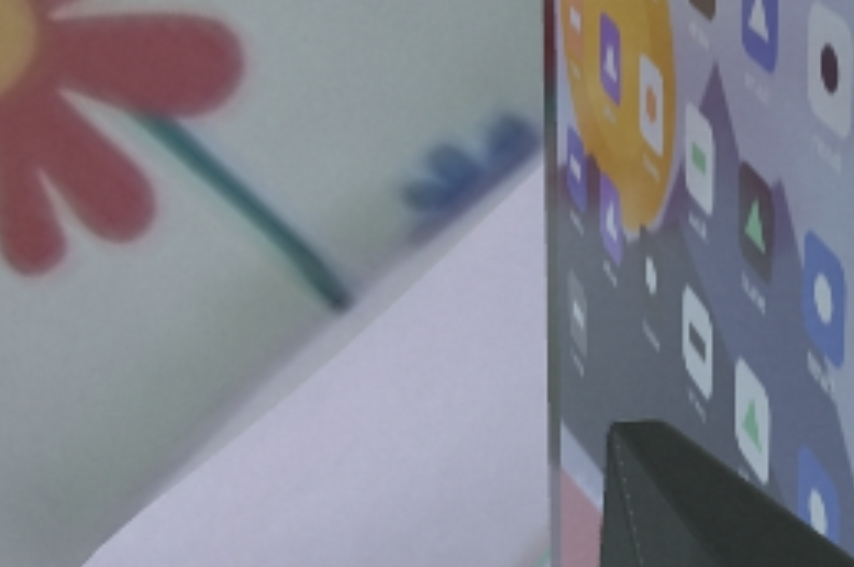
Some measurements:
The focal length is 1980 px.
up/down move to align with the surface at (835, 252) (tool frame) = Down: 2.3 cm.
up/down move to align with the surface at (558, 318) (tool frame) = Down: 10.3 cm.
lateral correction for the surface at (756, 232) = Right.
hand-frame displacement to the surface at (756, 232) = Right: 6.3 cm, down: 3.5 cm, forward: 8.1 cm.
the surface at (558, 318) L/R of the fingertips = Right.
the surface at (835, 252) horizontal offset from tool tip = Right: 6.2 cm.
